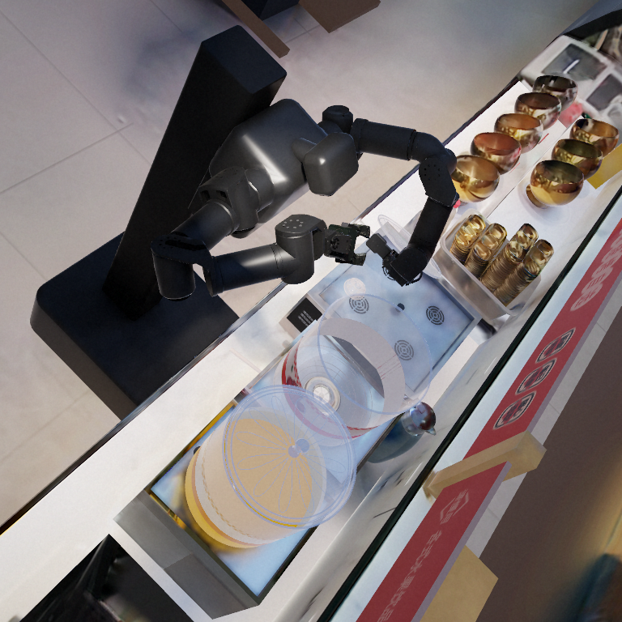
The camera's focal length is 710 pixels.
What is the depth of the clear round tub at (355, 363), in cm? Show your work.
Physical size ~ 31.1 cm
Opposite edges: (313, 325), (408, 410)
Size in the image = sqrt((408 - 313)**2 + (410 - 325)**2) = 127 px
Depth = focal length * physical size / size in the image = 710 * 31.1 / 127 = 173.9 cm
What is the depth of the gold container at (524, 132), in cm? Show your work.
Physical size ~ 21.8 cm
Opposite edges: (503, 114), (539, 144)
Size in the image = sqrt((539 - 503)**2 + (144 - 114)**2) = 47 px
Depth = focal length * physical size / size in the image = 710 * 21.8 / 47 = 329.3 cm
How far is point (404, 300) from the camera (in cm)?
237.9
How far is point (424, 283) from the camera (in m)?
2.454
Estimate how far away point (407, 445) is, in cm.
205.1
